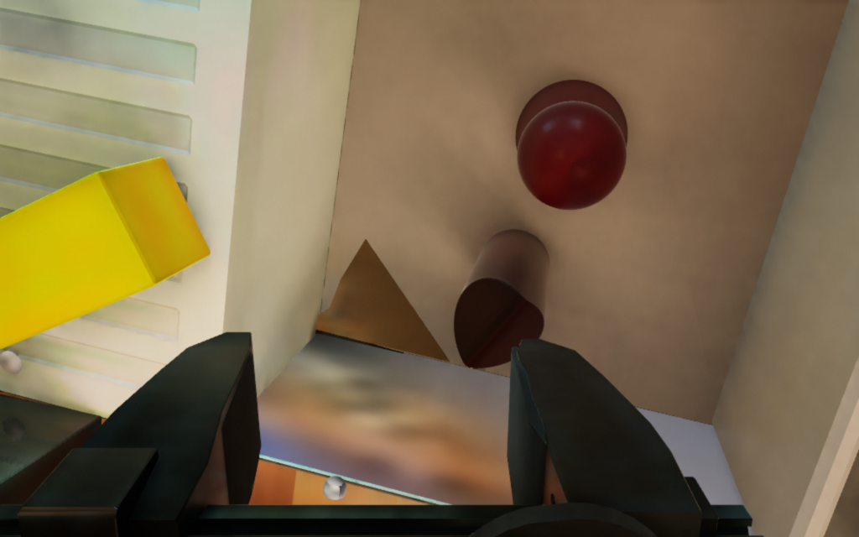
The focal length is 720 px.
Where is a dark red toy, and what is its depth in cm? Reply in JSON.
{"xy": [580, 167], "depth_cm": 19.1}
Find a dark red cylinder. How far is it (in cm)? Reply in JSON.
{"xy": [498, 322], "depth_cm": 20.4}
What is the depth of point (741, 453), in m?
0.238
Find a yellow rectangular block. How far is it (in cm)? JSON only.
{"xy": [50, 276], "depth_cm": 17.3}
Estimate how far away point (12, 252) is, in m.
0.173
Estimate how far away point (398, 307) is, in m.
0.289
